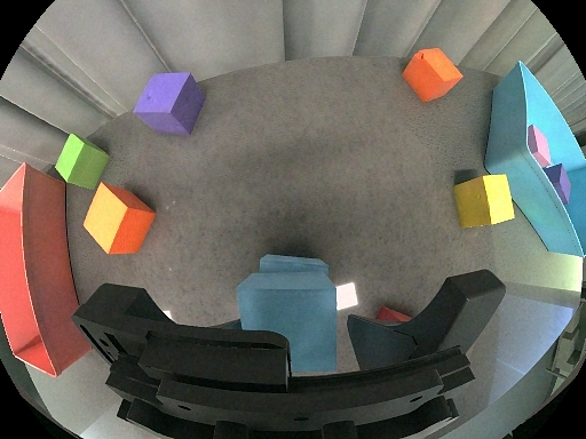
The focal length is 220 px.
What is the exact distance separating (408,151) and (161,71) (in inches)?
14.11

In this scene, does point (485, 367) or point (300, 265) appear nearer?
point (300, 265)

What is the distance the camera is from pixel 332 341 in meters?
0.12

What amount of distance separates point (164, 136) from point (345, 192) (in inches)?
9.92

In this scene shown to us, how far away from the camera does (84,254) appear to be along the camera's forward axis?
9.53 inches

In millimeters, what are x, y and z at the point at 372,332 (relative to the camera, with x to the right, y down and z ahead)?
(41, 58, 100)

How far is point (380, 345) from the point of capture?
89 mm

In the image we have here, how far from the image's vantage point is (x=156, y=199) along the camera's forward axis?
251 mm

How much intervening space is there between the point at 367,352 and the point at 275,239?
16.5 centimetres

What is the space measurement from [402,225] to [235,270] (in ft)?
0.68

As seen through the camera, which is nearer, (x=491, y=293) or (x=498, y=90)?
(x=491, y=293)

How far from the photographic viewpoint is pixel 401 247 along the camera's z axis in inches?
9.80

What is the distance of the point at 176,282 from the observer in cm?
24.2

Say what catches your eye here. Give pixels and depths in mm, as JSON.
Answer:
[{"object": "orange block", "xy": [424, 78], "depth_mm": 236}, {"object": "yellow block", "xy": [491, 204], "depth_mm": 191}, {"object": "blue block", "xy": [270, 261], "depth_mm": 187}, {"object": "green block", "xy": [79, 153], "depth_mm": 196}, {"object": "purple block", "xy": [169, 100], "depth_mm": 200}]

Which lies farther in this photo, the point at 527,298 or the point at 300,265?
the point at 527,298

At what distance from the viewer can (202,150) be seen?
10.10 inches

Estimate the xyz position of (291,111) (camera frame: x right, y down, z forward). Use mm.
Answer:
(-2, -138, 262)

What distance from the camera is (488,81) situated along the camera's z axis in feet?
0.92
